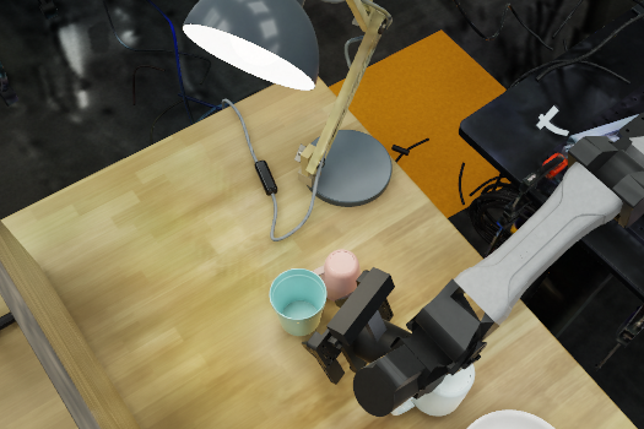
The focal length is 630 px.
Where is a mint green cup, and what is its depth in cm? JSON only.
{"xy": [299, 310], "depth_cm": 89.8}
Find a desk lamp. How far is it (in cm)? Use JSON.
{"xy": [360, 172], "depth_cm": 99.6}
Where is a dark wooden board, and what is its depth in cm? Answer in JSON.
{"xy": [107, 411], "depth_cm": 62.7}
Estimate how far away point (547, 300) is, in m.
1.316
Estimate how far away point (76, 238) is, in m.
0.931
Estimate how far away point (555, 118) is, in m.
1.080
